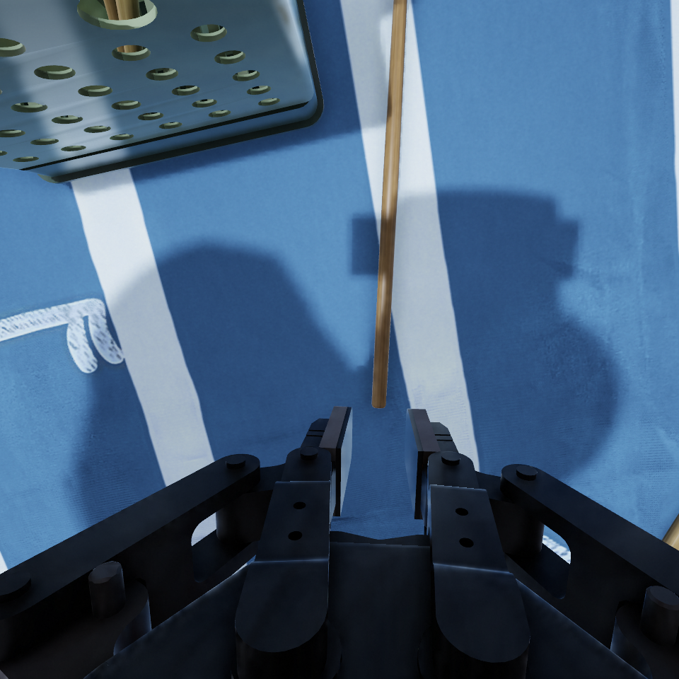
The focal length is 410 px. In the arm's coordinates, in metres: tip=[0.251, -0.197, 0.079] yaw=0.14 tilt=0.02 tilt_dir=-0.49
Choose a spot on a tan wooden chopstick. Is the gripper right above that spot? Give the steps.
Tan wooden chopstick: pixel (389, 165)
Going straight down, the gripper lands at: (376, 391)
Offset right in the image ~ 0.003 m
Offset up in the image ~ 0.104 m
Image right, in the arm's axes = (cos(yaw), sin(yaw)) = (cos(0.14), sin(0.14)) = (0.990, 0.140)
Image up, in the arm's axes = (-sin(yaw), cos(yaw)) = (-0.140, 0.990)
Move = offset right * image right + offset up * image up = 0.003 * (0.990, 0.140) + 0.104 * (-0.140, 0.990) = (-0.012, 0.103) m
Target = tip + move = (0.251, -0.197) + (-0.012, 0.103) = (0.239, -0.094) m
Distance to move = sqrt((-0.012)**2 + 0.103**2) = 0.104 m
Lined up (within 0.02 m)? 0.104 >= 0.02, so no
